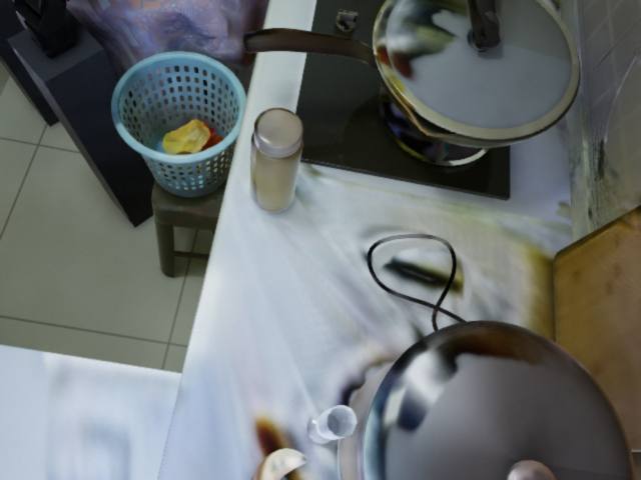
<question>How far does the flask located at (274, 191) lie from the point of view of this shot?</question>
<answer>Approximately 80.3 cm.</answer>
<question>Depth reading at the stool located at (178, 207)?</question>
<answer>Approximately 132.0 cm.</answer>
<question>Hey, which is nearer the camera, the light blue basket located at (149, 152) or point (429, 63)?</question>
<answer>Point (429, 63).</answer>
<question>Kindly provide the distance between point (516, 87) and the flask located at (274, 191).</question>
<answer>Approximately 39.5 cm.</answer>
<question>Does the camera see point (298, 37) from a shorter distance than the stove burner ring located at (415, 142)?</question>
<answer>Yep.</answer>
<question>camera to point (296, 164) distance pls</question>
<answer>Approximately 76.0 cm.</answer>
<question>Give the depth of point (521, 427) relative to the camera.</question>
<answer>Approximately 54.6 cm.</answer>
